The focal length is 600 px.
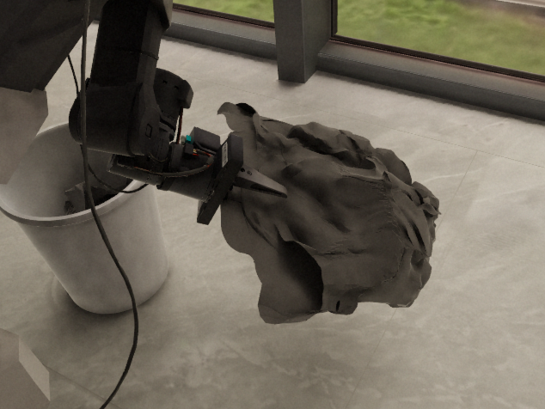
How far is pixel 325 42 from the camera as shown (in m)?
1.462

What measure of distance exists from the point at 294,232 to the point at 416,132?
63.2 cm

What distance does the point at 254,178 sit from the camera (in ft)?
2.292

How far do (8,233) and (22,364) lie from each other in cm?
83.7

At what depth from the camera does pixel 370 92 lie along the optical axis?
4.514 ft

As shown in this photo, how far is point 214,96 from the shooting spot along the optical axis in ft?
4.621

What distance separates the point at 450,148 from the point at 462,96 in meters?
0.173

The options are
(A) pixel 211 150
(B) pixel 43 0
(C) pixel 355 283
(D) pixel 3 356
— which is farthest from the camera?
(A) pixel 211 150

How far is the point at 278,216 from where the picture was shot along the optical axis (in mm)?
721

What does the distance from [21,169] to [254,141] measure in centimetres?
37.5

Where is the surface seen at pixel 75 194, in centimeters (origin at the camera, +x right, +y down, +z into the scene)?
(-29.7, -1.5, 90.6)

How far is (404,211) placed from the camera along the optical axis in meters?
0.710

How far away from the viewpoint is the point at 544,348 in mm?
865

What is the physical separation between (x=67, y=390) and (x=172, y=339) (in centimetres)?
16.5

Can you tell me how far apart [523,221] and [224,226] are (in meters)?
0.611

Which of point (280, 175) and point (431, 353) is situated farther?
point (431, 353)

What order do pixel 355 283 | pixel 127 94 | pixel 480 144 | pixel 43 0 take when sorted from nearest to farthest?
pixel 43 0 < pixel 127 94 < pixel 355 283 < pixel 480 144

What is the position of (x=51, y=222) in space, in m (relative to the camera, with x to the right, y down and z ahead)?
(-0.287, 0.024, 0.783)

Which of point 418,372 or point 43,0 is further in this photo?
point 418,372

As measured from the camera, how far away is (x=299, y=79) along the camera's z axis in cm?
141.9

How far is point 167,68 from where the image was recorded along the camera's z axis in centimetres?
152.0

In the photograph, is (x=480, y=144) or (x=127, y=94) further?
(x=480, y=144)

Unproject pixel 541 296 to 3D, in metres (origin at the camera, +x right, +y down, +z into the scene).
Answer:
(0.415, 0.142, 0.929)
